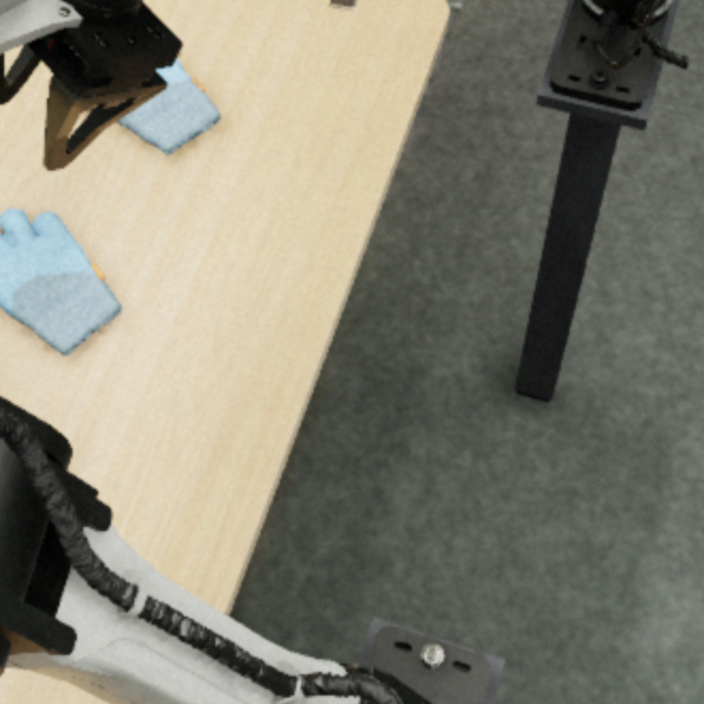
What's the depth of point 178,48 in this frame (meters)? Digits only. 0.75
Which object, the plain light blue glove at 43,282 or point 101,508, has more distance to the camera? plain light blue glove at 43,282
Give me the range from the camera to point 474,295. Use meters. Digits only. 1.73
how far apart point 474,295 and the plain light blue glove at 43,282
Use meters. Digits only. 0.81
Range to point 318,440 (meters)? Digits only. 1.64
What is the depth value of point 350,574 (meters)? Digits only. 1.57
